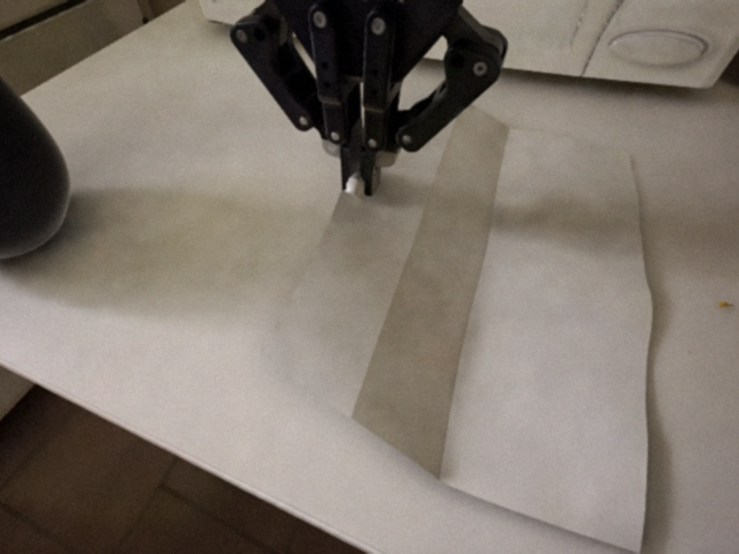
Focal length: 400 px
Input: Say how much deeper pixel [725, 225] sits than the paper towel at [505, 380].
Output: My estimate is 7.1 cm.
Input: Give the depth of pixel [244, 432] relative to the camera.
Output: Close to 19.0 cm.
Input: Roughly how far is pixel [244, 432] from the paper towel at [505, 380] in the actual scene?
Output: My estimate is 13.2 cm.
